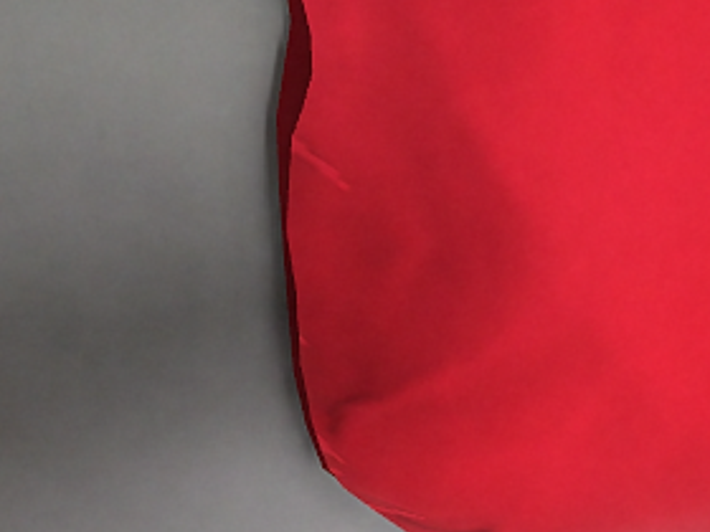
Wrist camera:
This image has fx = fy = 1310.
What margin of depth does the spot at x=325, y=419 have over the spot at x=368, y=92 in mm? Approximately 58 mm.
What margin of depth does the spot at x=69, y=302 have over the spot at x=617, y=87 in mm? Approximately 47 mm.
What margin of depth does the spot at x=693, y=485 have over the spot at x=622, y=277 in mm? Approximately 39 mm.
